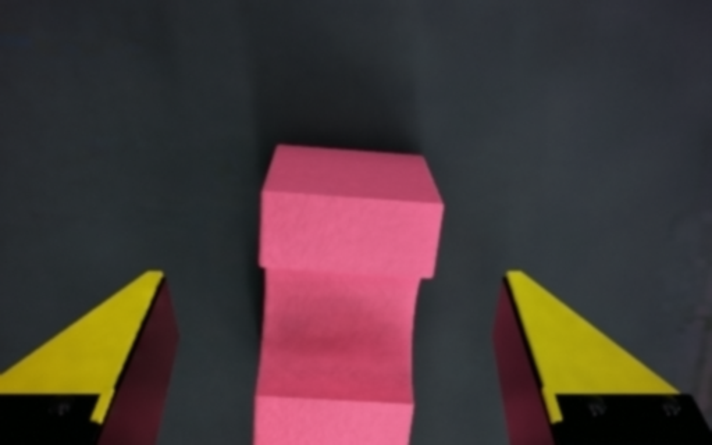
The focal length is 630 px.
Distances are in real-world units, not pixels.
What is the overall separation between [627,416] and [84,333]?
9.0cm

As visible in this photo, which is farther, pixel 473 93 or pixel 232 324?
pixel 232 324

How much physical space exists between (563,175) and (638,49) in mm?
40

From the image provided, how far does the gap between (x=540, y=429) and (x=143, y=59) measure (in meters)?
0.135

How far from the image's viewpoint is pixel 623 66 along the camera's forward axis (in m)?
0.174

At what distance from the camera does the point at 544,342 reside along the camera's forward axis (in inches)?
4.27

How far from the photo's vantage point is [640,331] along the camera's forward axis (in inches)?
8.18

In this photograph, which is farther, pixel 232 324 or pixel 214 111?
pixel 232 324

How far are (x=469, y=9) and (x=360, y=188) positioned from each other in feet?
0.192

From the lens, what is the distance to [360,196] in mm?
146

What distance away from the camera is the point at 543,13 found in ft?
0.552

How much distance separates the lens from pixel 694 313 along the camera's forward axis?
0.206m

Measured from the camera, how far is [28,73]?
0.561 ft

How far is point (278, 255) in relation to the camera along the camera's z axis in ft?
0.495

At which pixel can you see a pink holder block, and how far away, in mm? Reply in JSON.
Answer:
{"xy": [345, 333], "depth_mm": 179}

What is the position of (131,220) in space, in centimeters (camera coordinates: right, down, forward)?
(-6.7, -0.1, 18.8)

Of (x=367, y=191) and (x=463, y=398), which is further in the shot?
(x=463, y=398)

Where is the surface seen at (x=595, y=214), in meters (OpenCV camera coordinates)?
(0.073, -0.002, 0.191)
